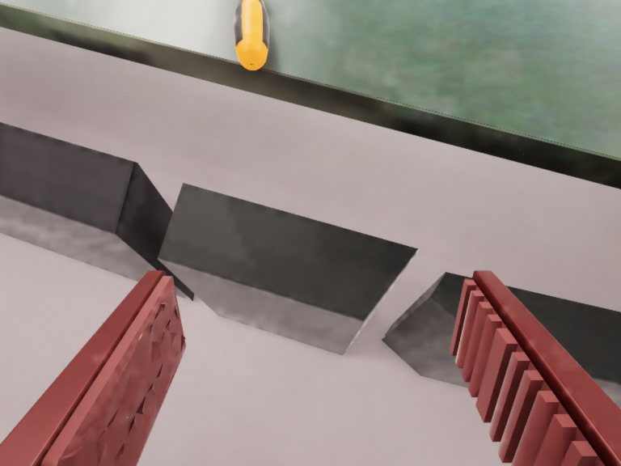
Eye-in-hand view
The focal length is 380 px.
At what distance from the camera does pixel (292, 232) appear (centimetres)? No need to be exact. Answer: 57 centimetres
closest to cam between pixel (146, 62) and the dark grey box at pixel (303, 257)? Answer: pixel (146, 62)
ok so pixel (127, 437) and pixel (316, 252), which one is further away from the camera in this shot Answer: pixel (316, 252)
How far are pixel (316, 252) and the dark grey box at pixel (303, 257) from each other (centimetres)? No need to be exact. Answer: 2 centimetres
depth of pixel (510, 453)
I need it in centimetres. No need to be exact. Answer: 7 centimetres
